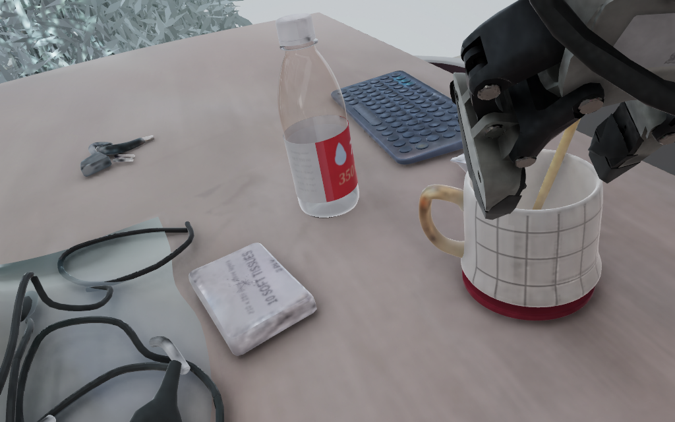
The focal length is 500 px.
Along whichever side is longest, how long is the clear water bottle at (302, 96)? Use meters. 0.150
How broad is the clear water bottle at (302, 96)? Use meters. 0.057
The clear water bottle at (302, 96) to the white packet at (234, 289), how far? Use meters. 0.158
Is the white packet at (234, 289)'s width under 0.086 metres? yep
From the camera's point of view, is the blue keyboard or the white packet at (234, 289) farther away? blue keyboard
